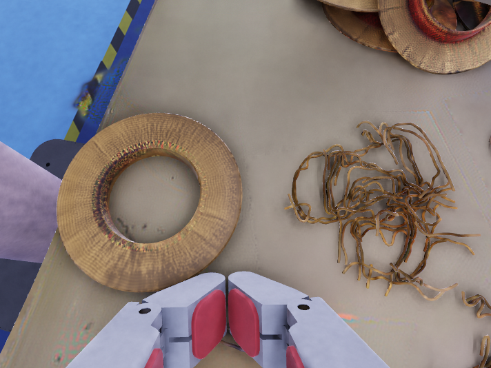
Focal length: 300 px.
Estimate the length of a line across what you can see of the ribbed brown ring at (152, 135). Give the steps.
True size ~ 13.4 cm
Opposite edges: (60, 238), (237, 165)
Apparent size = sqrt((237 - 60)**2 + (238 - 165)**2) = 191 px
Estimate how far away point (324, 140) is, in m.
0.253
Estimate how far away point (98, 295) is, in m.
0.208
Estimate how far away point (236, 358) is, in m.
0.192
